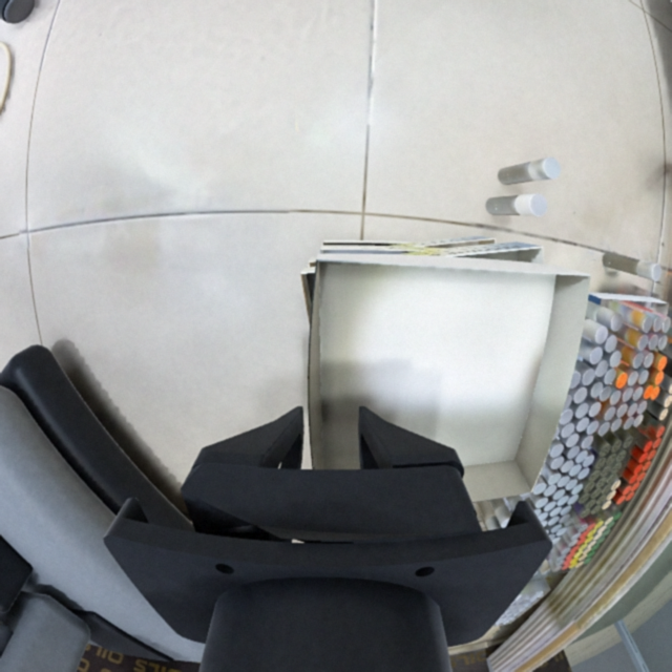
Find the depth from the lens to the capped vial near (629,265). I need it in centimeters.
The depth is 25.8 centimeters.
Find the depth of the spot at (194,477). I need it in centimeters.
The depth is 7.4 centimeters.
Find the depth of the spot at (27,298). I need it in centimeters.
The depth is 31.0 centimeters.
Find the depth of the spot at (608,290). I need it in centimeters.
The depth is 31.6 centimeters.
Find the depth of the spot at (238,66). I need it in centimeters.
The depth is 24.2 centimeters.
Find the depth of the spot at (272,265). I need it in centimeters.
The depth is 30.8 centimeters.
